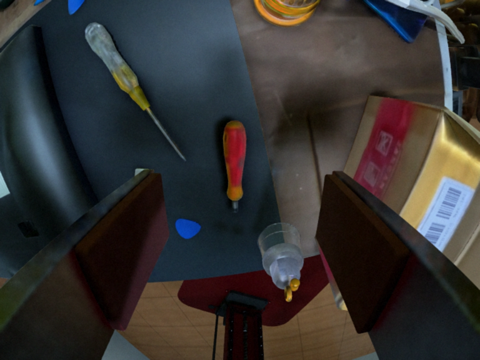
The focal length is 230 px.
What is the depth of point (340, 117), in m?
0.212
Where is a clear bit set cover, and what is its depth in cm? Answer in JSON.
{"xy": [285, 253], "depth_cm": 22.2}
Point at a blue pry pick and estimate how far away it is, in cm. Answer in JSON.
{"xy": [190, 229], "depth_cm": 26.3}
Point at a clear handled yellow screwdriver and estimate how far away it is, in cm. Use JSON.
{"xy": [107, 46], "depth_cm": 16.5}
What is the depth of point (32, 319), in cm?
1.9
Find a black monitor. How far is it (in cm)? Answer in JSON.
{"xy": [68, 144], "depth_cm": 21.2}
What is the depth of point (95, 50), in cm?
16.5
